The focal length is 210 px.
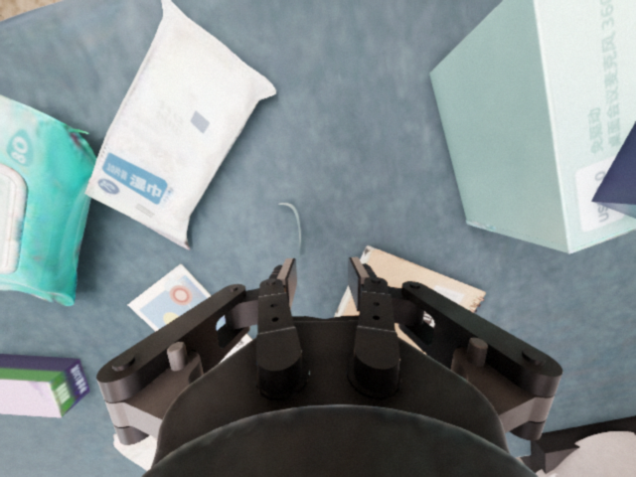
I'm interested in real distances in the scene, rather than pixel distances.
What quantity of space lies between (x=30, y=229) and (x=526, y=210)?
41.7 cm

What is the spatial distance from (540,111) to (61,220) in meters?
0.374

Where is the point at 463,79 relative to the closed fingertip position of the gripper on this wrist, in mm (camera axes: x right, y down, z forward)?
(112, -150, 14)

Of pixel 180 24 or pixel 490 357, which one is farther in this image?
pixel 180 24

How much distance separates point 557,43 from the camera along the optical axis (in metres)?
0.112

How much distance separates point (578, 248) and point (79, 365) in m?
0.551

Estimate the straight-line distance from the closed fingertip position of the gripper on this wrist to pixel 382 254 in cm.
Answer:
11.2

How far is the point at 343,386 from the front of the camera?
5.6 cm

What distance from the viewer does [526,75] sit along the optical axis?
124 mm

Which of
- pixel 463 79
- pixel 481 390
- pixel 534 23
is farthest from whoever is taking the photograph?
pixel 463 79

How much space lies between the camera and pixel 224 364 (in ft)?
0.210

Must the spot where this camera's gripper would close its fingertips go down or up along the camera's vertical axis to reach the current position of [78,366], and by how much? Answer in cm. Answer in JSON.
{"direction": "down", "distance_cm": 15.0}

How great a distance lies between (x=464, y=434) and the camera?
0.026 meters

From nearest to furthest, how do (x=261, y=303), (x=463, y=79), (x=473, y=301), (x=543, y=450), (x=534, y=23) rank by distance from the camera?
(x=261, y=303) → (x=534, y=23) → (x=463, y=79) → (x=473, y=301) → (x=543, y=450)

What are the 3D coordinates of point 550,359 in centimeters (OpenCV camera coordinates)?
(6.8, 3.6, 6.2)

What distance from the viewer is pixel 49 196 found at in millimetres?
182

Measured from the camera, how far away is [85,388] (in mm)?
300

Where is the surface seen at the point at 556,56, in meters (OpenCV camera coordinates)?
(0.127, -0.098, 0.113)

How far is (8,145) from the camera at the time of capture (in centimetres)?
17.3

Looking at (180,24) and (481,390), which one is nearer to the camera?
(481,390)

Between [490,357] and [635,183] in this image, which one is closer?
[490,357]

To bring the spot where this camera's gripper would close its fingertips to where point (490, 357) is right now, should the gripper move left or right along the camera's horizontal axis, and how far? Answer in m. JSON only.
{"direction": "right", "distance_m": 0.053}

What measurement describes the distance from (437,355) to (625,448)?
1.537 ft

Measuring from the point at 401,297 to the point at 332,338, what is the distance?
49 millimetres

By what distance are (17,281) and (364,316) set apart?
0.335m

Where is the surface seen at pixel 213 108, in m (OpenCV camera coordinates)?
(-0.092, -0.113, 0.185)

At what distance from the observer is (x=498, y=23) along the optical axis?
12.7 cm
